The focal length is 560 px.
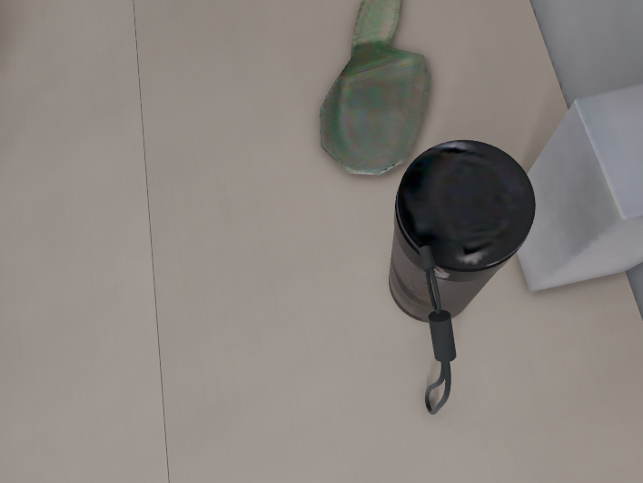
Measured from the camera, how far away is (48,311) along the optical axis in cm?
49.9

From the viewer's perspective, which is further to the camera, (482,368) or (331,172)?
(331,172)

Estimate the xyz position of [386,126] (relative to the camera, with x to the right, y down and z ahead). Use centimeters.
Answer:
(6.0, -10.5, 51.2)

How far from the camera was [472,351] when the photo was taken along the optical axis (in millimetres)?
456

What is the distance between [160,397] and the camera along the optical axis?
0.468 meters

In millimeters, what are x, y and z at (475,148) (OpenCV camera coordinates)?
(83, -50, 298)

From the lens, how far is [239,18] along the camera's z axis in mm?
574

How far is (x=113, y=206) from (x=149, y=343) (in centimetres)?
13.6

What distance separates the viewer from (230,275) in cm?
49.4

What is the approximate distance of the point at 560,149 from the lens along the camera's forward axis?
344mm

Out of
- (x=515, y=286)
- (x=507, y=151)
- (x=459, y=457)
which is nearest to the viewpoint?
(x=459, y=457)

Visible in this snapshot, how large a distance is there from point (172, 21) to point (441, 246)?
43.7 centimetres

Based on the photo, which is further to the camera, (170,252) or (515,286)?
(170,252)

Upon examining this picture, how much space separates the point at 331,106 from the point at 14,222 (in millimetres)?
322

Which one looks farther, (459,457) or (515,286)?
(515,286)

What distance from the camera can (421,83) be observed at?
52.5cm

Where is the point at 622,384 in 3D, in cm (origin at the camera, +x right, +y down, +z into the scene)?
(23.6, 11.2, 43.9)

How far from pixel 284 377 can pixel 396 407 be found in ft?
0.310

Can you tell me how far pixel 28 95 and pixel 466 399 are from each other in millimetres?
517

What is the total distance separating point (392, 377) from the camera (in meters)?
0.456

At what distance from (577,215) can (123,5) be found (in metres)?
0.505

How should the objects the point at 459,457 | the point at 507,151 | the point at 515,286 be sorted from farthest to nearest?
1. the point at 507,151
2. the point at 515,286
3. the point at 459,457

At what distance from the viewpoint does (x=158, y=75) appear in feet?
1.845
